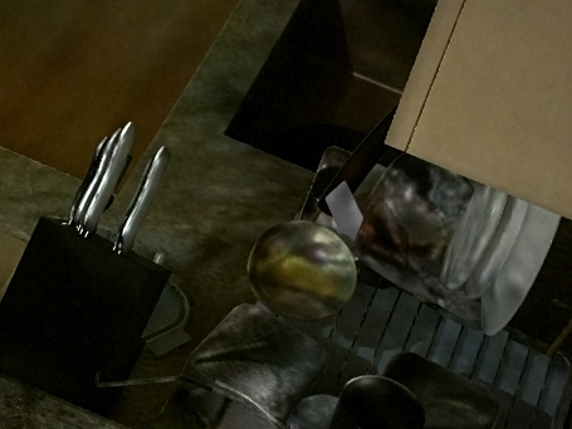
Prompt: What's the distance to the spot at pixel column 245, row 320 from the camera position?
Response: I'd estimate 2.32 m.

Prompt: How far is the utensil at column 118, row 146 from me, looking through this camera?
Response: Looks like 2.14 m.

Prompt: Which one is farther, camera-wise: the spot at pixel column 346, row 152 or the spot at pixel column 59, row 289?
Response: That would be the spot at pixel column 346, row 152.

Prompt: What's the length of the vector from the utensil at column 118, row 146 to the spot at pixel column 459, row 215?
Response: I'd say 0.49 m.

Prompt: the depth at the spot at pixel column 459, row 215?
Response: Looks like 2.46 m.

